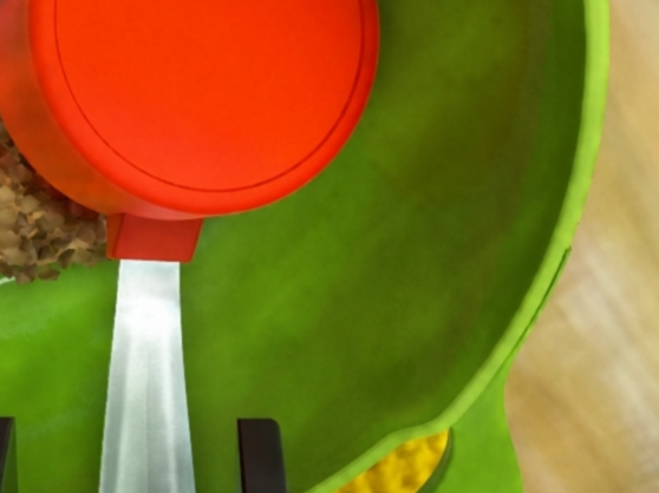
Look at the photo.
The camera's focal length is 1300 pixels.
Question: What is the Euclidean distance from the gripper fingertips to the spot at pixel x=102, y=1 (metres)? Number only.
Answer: 0.075

